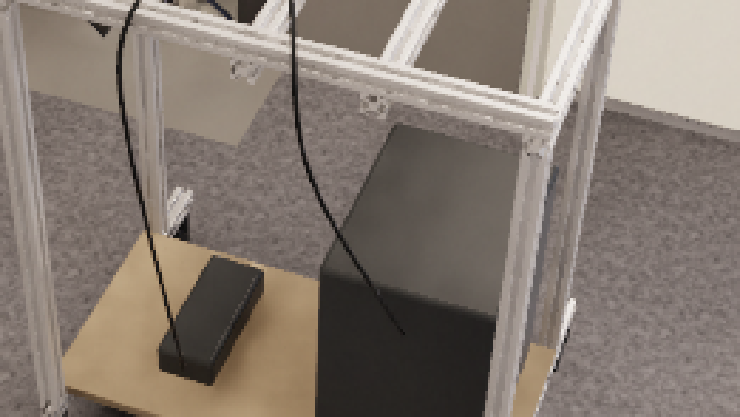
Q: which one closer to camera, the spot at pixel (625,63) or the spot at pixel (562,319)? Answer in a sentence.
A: The spot at pixel (562,319) sits closer.
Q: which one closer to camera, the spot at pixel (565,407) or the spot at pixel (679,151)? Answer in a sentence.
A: The spot at pixel (565,407) sits closer.
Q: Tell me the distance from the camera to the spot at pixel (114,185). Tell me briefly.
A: About 2.02 metres from the camera.
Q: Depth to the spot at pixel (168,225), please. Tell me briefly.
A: 1.87 metres, roughly.
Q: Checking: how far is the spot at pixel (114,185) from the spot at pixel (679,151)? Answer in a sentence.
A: I get 0.68 metres.
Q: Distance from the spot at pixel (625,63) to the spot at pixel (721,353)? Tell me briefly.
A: 0.40 metres or so.
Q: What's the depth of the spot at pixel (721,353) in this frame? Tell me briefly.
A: Roughly 1.88 metres.
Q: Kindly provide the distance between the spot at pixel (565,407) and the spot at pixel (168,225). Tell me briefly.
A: roughly 0.47 metres
